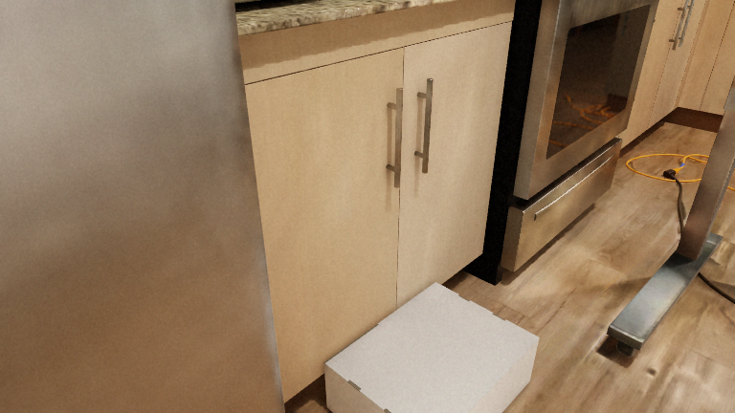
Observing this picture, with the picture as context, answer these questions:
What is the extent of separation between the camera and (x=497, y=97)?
124.5 cm

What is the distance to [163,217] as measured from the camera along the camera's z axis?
0.471 m

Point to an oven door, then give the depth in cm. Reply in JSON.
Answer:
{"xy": [610, 32], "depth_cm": 138.1}

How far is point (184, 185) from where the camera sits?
18.80 inches

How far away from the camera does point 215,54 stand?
0.461 m

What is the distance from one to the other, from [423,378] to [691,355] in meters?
0.746

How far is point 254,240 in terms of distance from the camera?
0.573 metres

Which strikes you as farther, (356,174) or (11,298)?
(356,174)

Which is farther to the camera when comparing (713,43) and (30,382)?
(713,43)

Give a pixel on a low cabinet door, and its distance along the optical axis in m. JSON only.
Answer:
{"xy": [438, 112], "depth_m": 1.081}

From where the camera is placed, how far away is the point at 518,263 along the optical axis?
1459 millimetres

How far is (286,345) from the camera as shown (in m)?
0.969

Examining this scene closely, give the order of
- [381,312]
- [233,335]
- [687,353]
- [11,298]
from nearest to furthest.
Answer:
1. [11,298]
2. [233,335]
3. [381,312]
4. [687,353]

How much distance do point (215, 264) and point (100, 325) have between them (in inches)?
4.82

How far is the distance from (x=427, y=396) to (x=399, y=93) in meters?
0.589

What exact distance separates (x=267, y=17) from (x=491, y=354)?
0.813 m

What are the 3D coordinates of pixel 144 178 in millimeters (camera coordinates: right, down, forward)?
(-196, -25, 445)

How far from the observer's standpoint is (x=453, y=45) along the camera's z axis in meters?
1.038

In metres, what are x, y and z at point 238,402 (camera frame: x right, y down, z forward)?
(-0.163, 0.249, 0.639)
